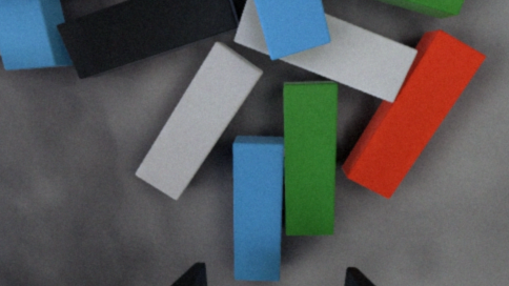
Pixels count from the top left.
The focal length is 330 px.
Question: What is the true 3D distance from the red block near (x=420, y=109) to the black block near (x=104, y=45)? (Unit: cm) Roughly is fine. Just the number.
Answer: 10

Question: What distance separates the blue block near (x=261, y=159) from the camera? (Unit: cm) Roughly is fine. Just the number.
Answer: 11

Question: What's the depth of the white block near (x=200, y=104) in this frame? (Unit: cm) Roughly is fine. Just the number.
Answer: 10

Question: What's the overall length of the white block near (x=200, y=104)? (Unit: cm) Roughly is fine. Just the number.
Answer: 5

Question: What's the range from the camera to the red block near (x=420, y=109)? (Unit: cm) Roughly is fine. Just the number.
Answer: 10

